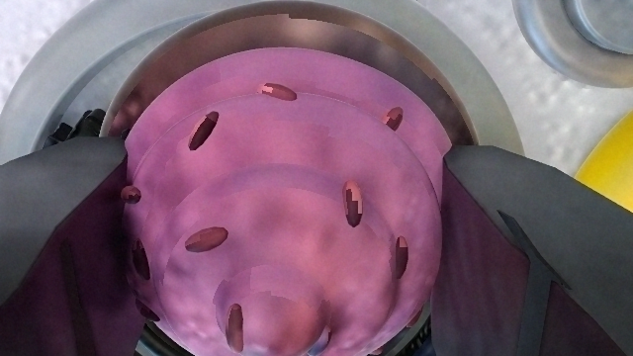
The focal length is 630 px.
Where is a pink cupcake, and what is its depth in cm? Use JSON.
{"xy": [227, 253], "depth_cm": 6.1}
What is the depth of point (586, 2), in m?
0.132
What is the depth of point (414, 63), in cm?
7.6
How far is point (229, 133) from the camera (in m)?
0.064
